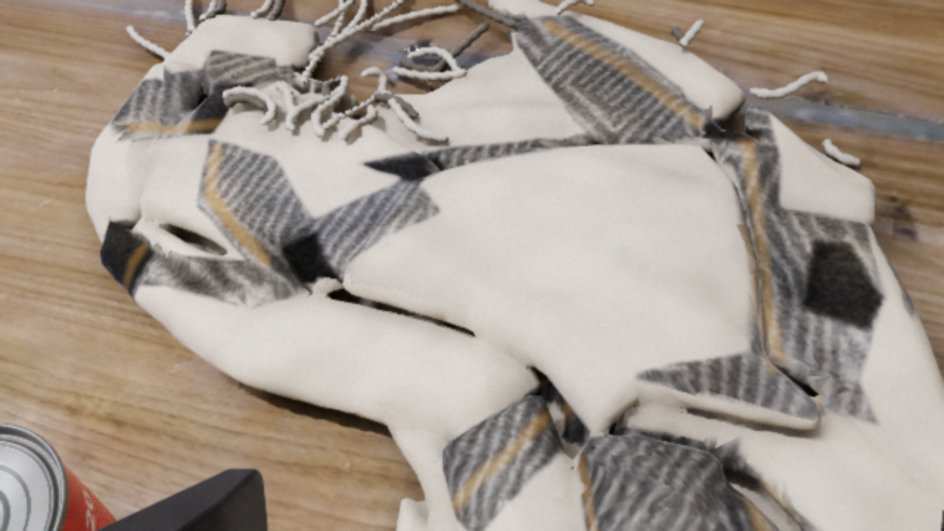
aim check on the point at (509,269), tolerance 50 mm
(yes/no) -> yes
Please find the distance between the point at (840,356) and the gripper's fingertips. -> 268 mm
fingertips to the point at (266,316) under 100 mm? (yes/no) -> no
Along the gripper's pointing direction, how far is the fingertip plane from the point at (509,269)? -> 253 mm
